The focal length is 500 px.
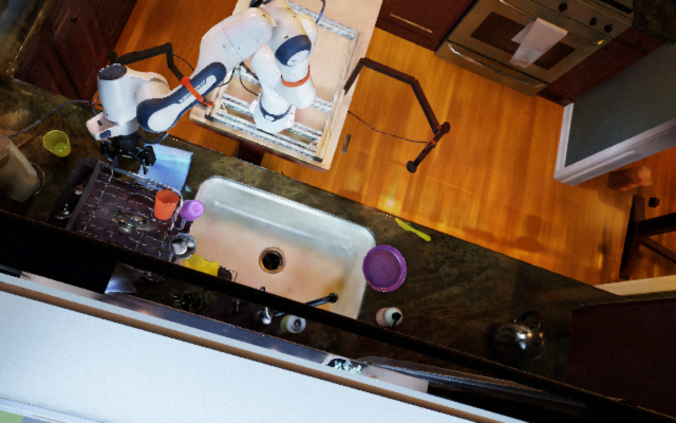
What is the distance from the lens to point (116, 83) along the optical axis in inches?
49.00

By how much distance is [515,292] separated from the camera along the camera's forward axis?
210.3 cm

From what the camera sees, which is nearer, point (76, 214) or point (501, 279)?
point (76, 214)

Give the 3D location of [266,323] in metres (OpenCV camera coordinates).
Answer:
(-0.226, 0.354, 1.586)

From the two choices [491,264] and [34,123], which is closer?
[34,123]

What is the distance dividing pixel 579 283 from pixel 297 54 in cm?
162.3

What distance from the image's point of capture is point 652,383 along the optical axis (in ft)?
4.00

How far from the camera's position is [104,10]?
7.992 feet

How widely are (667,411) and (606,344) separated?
25.5cm

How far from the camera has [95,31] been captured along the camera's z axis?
7.912 ft

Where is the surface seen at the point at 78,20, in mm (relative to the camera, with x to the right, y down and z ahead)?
(-1141, -839, 2199)

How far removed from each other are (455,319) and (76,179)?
1484 millimetres

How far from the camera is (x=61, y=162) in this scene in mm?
1755

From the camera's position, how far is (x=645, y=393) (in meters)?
1.23

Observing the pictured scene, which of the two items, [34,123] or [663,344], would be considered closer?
[663,344]

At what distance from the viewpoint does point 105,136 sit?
1334 mm

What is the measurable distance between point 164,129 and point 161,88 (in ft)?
0.35

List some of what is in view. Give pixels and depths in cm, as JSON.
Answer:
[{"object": "kettle", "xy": [515, 347], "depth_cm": 185.7}, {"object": "hand soap bottle", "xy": [385, 315], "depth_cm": 181.7}, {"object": "purple plate", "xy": [387, 270], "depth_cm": 197.2}, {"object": "potted plant", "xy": [190, 301], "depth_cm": 170.6}]
